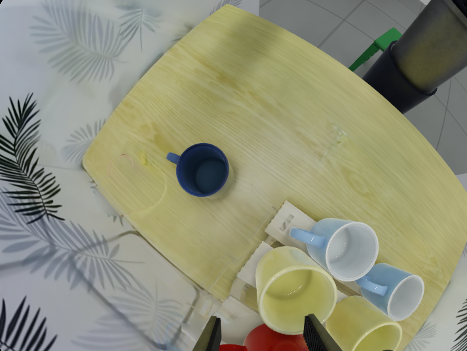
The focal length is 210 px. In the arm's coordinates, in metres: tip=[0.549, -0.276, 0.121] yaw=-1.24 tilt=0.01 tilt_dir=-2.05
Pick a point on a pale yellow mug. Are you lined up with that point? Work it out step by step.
Pale yellow mug: pixel (280, 272)
Where the gripper would land: (260, 305)
Gap right in the image ≈ 0.018 m
Gap up in the image ≈ 0.034 m
Image right, in the arm's axes = (cos(yaw), sin(yaw)) = (cos(-1.24), sin(-1.24)) = (0.325, -0.946)
Image up, in the arm's axes = (-sin(yaw), cos(yaw)) = (0.946, 0.325)
Move = gap right · image right + gap up · image up = 0.018 · (0.325, -0.946) + 0.034 · (0.946, 0.325) = (0.038, -0.006) m
New position = tip + move = (0.549, -0.276) + (0.038, -0.006) = (0.587, -0.282) m
Distance to move = √(0.038² + (-0.006)²) = 0.038 m
Lined up (within 0.02 m)? 0.038 ≥ 0.02, so no
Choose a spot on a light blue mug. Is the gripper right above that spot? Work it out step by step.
Light blue mug: pixel (330, 238)
Where the gripper would land: (260, 305)
Gap right in the image ≈ 0.089 m
Gap up in the image ≈ 0.053 m
Image right, in the arm's axes = (cos(yaw), sin(yaw)) = (cos(-1.24), sin(-1.24)) = (0.325, -0.946)
Image up, in the arm's axes = (-sin(yaw), cos(yaw)) = (0.946, 0.325)
Move = gap right · image right + gap up · image up = 0.089 · (0.325, -0.946) + 0.053 · (0.946, 0.325) = (0.079, -0.067) m
New position = tip + move = (0.549, -0.276) + (0.079, -0.067) = (0.628, -0.343) m
Distance to move = √(0.079² + (-0.067)²) = 0.104 m
Lined up (within 0.02 m)? 0.104 ≥ 0.02, so no
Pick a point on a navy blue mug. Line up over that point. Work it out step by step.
Navy blue mug: pixel (207, 162)
Where the gripper would land: (260, 305)
Gap right in the image ≈ -0.089 m
Gap up in the image ≈ 0.174 m
Image right, in the arm's axes = (cos(yaw), sin(yaw)) = (cos(-1.24), sin(-1.24)) = (0.325, -0.946)
Image up, in the arm's axes = (-sin(yaw), cos(yaw)) = (0.946, 0.325)
Move = gap right · image right + gap up · image up = -0.089 · (0.325, -0.946) + 0.174 · (0.946, 0.325) = (0.136, 0.141) m
New position = tip + move = (0.549, -0.276) + (0.136, 0.141) = (0.685, -0.135) m
Distance to move = √(0.136² + 0.141²) = 0.196 m
Lined up before the move (within 0.02 m)? 0.196 ≥ 0.02, so no
